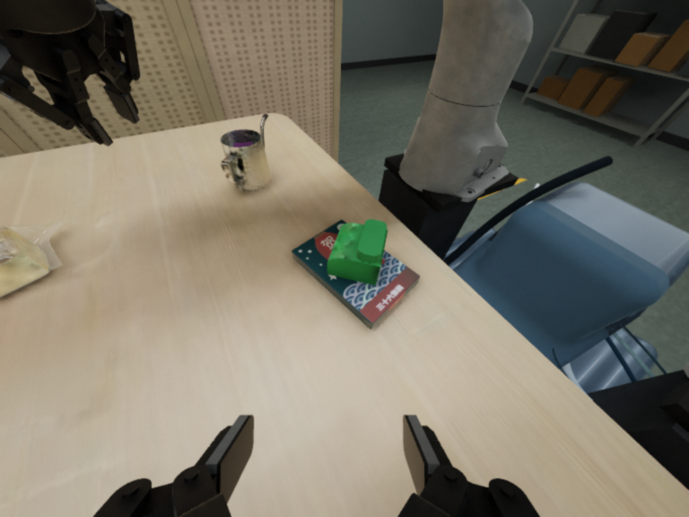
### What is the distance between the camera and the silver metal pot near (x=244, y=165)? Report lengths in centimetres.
Approx. 39.7 centimetres.

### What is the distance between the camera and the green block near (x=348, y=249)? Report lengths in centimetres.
Approx. 28.3 centimetres.

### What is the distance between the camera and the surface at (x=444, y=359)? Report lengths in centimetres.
Approx. 26.5 centimetres.

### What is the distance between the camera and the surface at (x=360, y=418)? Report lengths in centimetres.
Approx. 22.7 centimetres.

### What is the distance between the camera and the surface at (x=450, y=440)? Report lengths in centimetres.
Approx. 22.0 centimetres.

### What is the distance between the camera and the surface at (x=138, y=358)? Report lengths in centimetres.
Approx. 25.1 centimetres.

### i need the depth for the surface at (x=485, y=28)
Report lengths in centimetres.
Approx. 28.2 centimetres.

